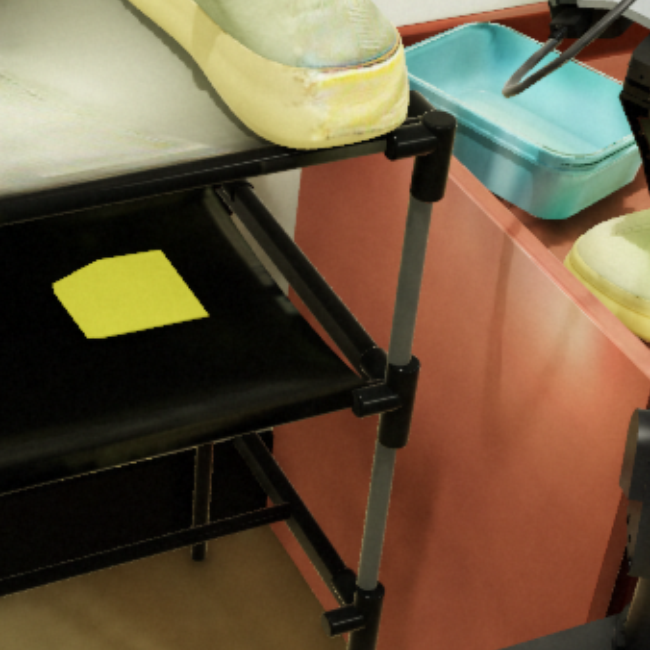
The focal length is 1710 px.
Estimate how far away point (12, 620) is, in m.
1.352
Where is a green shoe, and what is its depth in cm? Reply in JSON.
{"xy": [229, 12], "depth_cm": 86.8}
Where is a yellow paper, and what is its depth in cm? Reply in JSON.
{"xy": [100, 306], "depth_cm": 105.2}
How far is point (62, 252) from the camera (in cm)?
109.7
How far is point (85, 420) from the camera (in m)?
0.965
